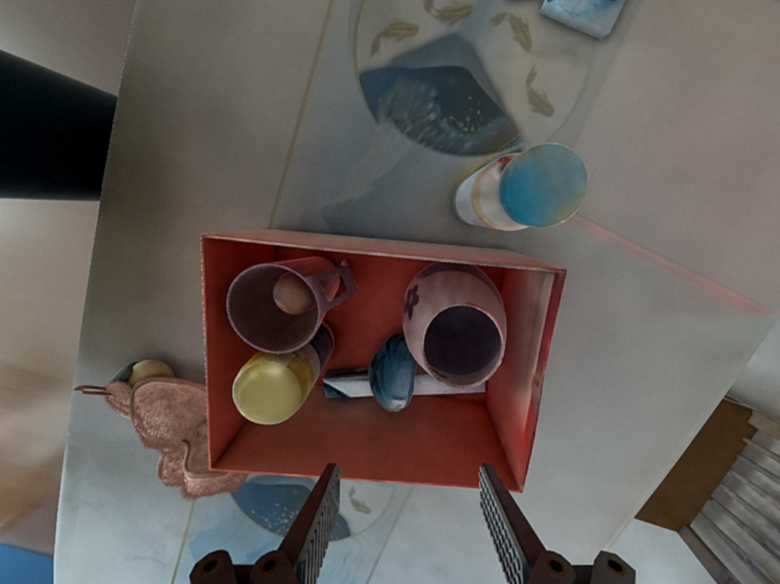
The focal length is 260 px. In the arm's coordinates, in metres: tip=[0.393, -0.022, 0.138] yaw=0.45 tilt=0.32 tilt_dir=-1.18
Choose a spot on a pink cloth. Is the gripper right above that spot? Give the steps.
Pink cloth: pixel (169, 417)
Going straight down, the gripper lands at: (409, 366)
Error right in the picture ≈ -0.271 m
Error up in the picture ≈ -0.072 m
Picture right, in the arm's axes = (cos(yaw), sin(yaw)) = (cos(0.45), sin(0.45)) = (0.900, 0.435)
Picture up, in the arm's axes = (-sin(yaw), cos(yaw)) = (-0.435, 0.900)
Move = error right × picture right + error up × picture up = -0.271 × (0.900, 0.435) + (-0.072) × (-0.435, 0.900) = (-0.213, -0.183) m
New position = tip + move = (0.393, -0.022) + (-0.213, -0.183) = (0.180, -0.205) m
Length of the move = √((-0.213)² + (-0.183)²) = 0.281 m
Lined up (within 0.02 m)? 0.281 ≥ 0.02, so no
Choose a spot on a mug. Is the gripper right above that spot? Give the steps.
Mug: pixel (252, 282)
Going straight down, the gripper lands at: (409, 366)
Error right in the picture ≈ -0.138 m
Error up in the picture ≈ 0.096 m
Picture right, in the arm's axes = (cos(yaw), sin(yaw)) = (cos(0.45), sin(0.45)) = (0.900, 0.435)
Picture up, in the arm's axes = (-sin(yaw), cos(yaw)) = (-0.435, 0.900)
Move = error right × picture right + error up × picture up = -0.138 × (0.900, 0.435) + 0.096 × (-0.435, 0.900) = (-0.166, 0.026) m
New position = tip + move = (0.393, -0.022) + (-0.166, 0.026) = (0.227, 0.004) m
Length of the move = √((-0.166)² + 0.026²) = 0.168 m
Lined up (within 0.02 m)? 0.168 ≥ 0.02, so no
